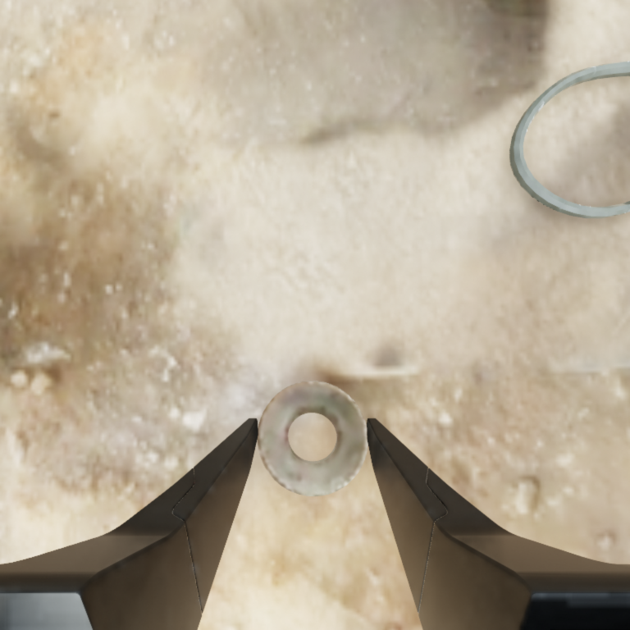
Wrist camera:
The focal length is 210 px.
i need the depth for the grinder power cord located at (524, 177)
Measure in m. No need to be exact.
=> About 0.12 meters.
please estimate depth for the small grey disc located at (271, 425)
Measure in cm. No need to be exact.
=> About 11 centimeters.
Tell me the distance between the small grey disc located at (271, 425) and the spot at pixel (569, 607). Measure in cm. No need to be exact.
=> About 10 centimeters.
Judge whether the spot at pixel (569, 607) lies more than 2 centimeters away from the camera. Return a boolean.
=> True
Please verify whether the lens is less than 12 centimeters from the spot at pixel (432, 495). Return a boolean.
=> True
